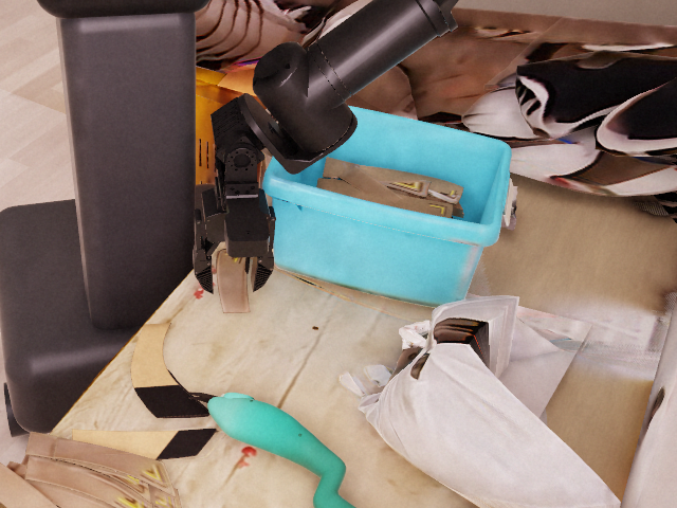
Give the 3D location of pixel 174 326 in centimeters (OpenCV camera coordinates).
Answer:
(-21.5, 9.5, 116.3)

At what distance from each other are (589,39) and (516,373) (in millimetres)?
785

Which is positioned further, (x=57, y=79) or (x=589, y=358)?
(x=57, y=79)

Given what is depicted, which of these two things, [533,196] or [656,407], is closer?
[656,407]

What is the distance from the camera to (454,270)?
1.181 meters

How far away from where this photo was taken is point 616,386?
1.169 m

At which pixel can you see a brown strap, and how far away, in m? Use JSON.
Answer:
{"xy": [232, 280], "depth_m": 1.236}

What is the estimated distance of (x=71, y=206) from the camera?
1.754m

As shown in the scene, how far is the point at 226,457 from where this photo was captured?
101.9 cm

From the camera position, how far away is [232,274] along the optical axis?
1246 mm

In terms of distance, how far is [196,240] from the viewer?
113.6cm

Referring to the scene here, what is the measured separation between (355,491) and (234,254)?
11.84 inches

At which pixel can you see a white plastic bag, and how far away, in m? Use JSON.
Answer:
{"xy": [487, 356], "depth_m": 1.057}

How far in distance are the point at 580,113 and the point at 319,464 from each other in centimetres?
80.6

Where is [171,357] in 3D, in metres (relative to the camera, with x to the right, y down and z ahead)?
(-0.210, 0.130, 1.123)

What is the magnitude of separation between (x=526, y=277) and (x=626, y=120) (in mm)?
356

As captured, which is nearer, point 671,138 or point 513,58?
point 671,138

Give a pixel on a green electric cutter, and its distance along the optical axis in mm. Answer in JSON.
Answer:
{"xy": [232, 415], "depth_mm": 1021}

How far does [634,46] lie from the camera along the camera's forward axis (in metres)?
1.661

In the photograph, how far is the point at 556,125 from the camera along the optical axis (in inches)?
57.61
